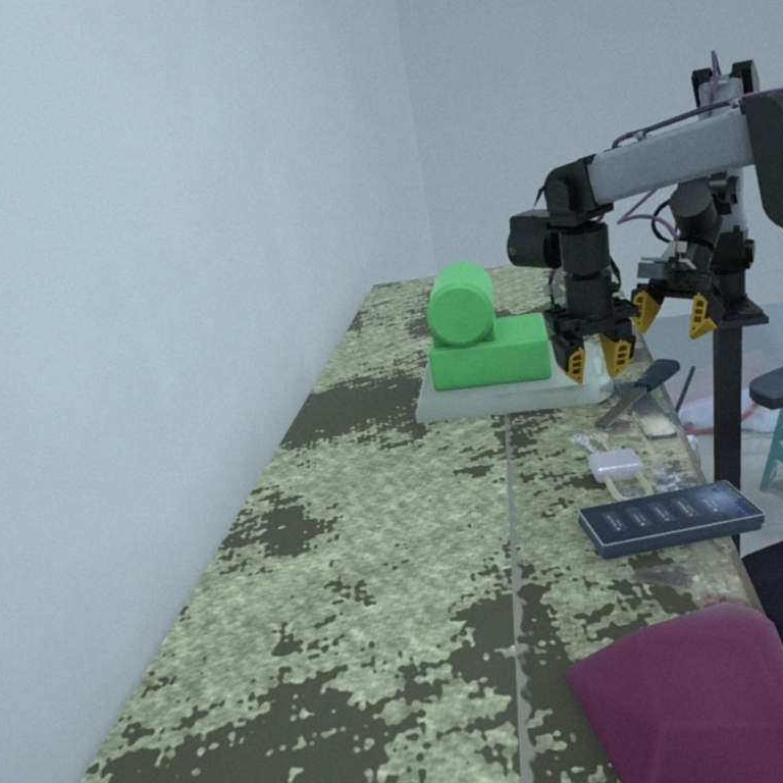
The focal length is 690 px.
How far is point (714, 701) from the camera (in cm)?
47.6
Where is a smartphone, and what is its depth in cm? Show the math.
Position in the image: (718, 520)
Edge pixels: (587, 535), (753, 503)
Span in pixels = sqrt((753 - 587)^2 + (535 - 503)^2) = 169 px
Real span: about 17.6 cm
Depth = focal length * real span / span in pixels = 690 * 17.6 / 169 = 71.9 cm
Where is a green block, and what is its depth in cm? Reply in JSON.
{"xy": [459, 363], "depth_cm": 111.0}
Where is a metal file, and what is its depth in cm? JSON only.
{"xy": [651, 381], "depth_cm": 104.7}
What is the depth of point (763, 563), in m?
1.256
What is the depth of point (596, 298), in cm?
84.0
